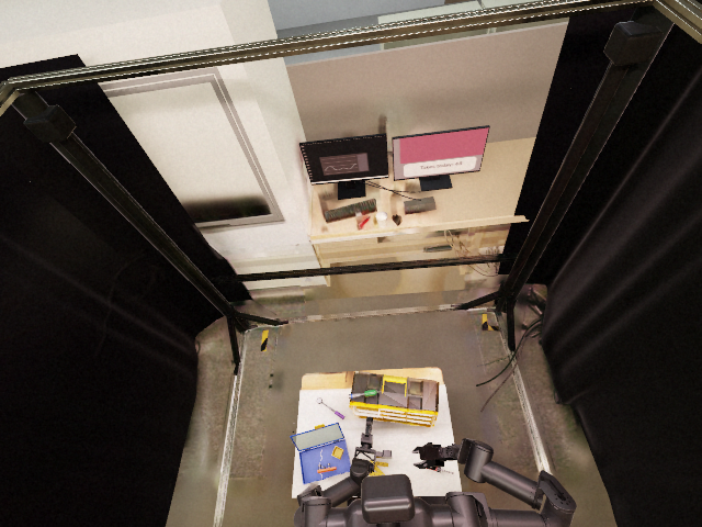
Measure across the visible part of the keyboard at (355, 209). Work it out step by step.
True size: about 37.5 cm
Edge pixels: (324, 217), (376, 205)
Size in the image = sqrt((376 - 324)^2 + (217 - 205)^2) = 53 px
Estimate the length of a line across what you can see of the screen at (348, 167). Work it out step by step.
True size: about 55.7 cm
Edge pixels: (308, 172), (388, 163)
Size in the image = sqrt((388 - 308)^2 + (172 - 163)^2) = 81 px
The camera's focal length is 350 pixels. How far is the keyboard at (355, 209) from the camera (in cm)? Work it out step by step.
Distance = focal length * true size / size in the image = 350 * 37.5 / 53 = 247.6 cm
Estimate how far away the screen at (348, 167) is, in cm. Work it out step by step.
Distance = focal length * true size / size in the image = 350 * 55.7 / 81 = 240.7 cm
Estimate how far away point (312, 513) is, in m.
1.067
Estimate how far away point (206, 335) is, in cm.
293.0
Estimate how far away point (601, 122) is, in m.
1.328
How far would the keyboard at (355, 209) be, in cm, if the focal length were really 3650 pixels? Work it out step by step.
Distance = focal length * true size / size in the image = 3650 * 37.5 / 53 = 2582.5 cm
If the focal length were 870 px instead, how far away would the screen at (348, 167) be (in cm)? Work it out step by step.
Distance = focal length * true size / size in the image = 870 * 55.7 / 81 = 598.3 cm
